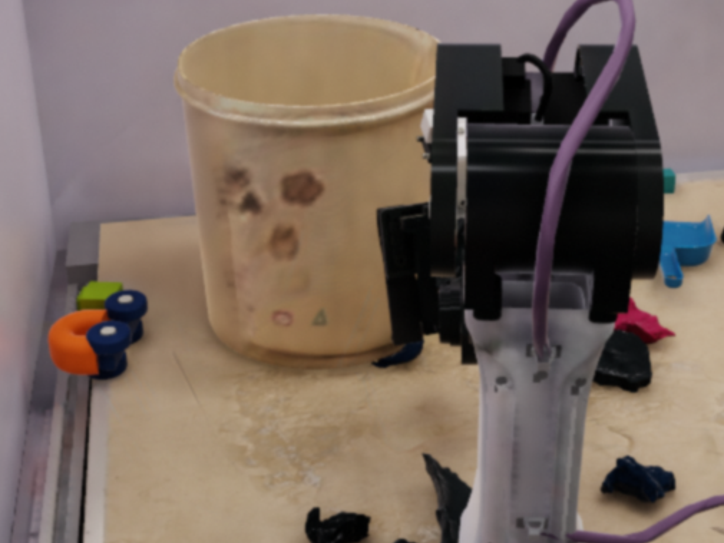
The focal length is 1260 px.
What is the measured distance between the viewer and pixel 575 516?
0.595 meters

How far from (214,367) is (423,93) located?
0.300m

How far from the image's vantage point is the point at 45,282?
4.182ft

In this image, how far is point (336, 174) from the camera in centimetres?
99.0

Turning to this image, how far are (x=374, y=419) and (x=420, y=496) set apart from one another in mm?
102

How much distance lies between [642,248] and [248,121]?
53.1 cm

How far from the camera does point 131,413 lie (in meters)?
1.039

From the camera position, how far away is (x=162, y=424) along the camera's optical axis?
102.4 cm

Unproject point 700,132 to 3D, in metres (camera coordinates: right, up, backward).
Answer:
(0.385, 0.158, -1.420)

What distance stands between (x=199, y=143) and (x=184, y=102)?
39 mm

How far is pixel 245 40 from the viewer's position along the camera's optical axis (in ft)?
3.759

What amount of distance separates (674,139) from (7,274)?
0.760 metres

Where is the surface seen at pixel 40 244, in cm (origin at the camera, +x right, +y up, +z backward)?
(-31.9, 2.8, -126.0)

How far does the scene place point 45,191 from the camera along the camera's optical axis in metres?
1.315

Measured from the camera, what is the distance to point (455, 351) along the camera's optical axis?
1.110 m

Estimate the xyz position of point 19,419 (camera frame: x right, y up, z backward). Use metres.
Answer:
(-0.285, -0.122, -1.069)

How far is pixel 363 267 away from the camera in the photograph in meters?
1.042

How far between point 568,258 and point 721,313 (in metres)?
0.711
